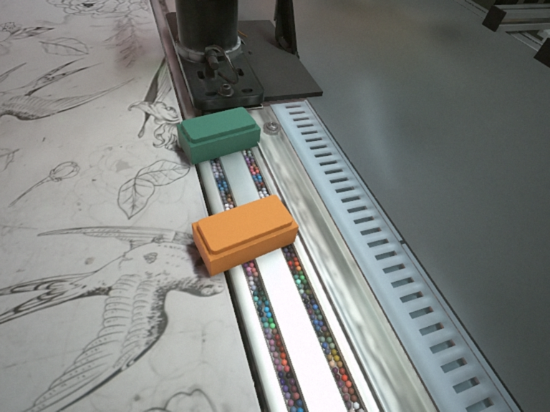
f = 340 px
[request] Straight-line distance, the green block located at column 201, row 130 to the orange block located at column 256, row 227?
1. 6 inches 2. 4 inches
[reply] 2
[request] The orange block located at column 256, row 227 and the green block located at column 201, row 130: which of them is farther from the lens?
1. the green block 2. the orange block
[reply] 1
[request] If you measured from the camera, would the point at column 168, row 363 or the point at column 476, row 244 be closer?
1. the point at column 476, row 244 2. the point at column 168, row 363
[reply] 2
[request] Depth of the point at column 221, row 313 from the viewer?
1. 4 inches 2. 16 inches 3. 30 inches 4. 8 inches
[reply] 4
